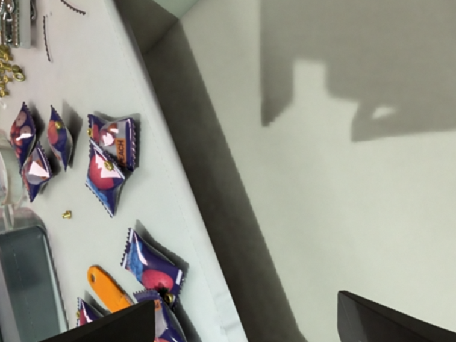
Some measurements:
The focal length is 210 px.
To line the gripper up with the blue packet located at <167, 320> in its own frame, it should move 5.7 cm to the left and 5.6 cm down.
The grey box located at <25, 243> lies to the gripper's left.
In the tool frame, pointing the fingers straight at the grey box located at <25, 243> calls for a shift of 23.7 cm to the left and 3.5 cm down.
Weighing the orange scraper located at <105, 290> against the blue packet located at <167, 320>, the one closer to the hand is the blue packet.
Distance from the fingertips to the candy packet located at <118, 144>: 14.0 cm.
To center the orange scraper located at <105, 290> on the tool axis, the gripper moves 13.3 cm to the left and 6.6 cm down.
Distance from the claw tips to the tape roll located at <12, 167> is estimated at 32.5 cm.
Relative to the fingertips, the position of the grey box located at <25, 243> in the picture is higher.
